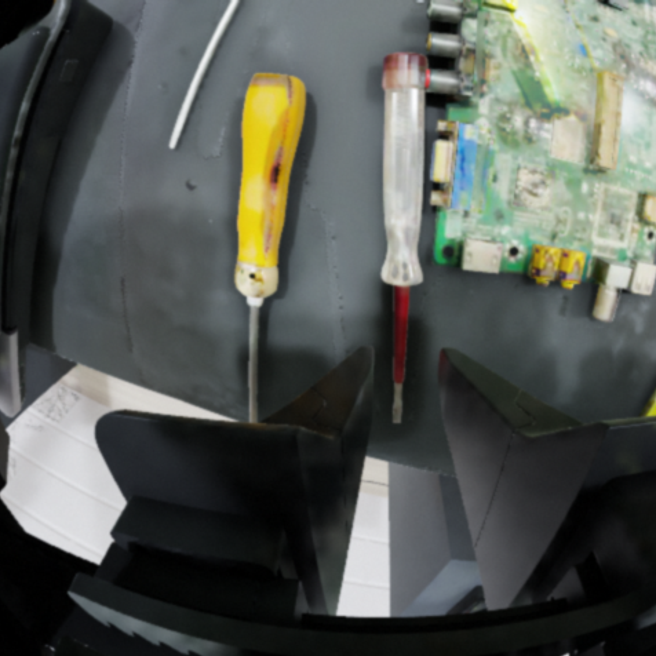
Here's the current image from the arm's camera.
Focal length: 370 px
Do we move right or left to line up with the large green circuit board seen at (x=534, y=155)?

right

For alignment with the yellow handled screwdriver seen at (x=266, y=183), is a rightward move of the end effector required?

no

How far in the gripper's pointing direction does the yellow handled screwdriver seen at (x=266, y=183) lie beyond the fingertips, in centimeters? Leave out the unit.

2.4

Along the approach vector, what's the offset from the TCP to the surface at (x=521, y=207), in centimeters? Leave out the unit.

3.7

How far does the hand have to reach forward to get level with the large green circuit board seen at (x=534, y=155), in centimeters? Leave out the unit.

3.7

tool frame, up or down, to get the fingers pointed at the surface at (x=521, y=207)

up

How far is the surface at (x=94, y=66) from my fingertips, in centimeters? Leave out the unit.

18.4

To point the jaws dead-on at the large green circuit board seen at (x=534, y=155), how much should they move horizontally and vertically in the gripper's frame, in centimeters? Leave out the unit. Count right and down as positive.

(4.9, -6.5)

